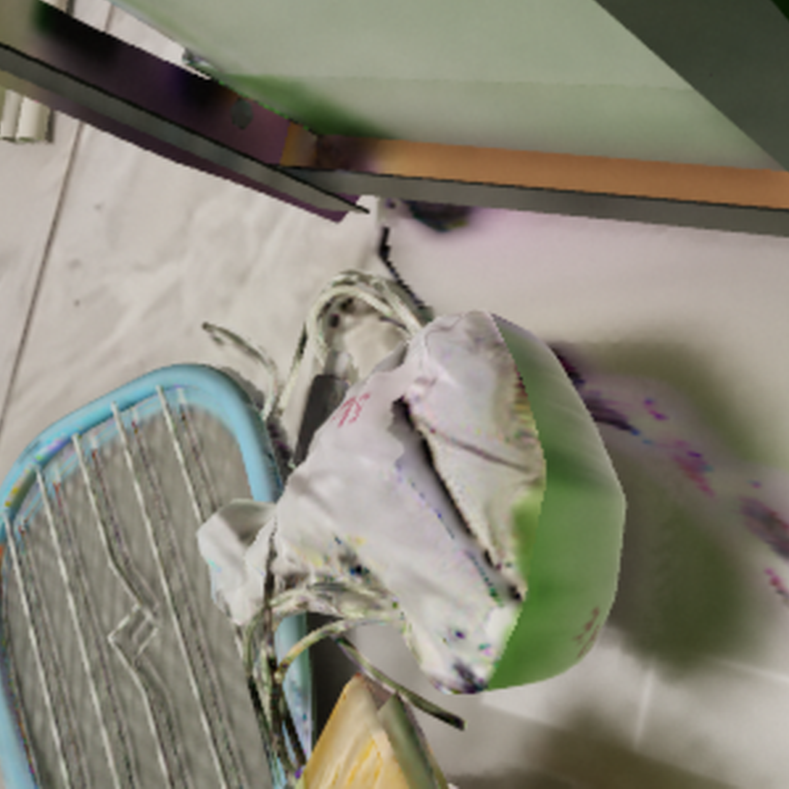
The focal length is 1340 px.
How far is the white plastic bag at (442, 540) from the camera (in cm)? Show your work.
Real size ≈ 12.6 cm
Endpoints: (327, 417), (564, 672)
Apparent size = √((564 − 327)² + (672 − 417)²) = 348 px
Depth = focal length × real size ÷ apparent size = 1340 × 12.6 ÷ 348 = 48.5 cm
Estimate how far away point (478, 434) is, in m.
0.459
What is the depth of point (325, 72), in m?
0.463
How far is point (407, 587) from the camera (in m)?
0.447
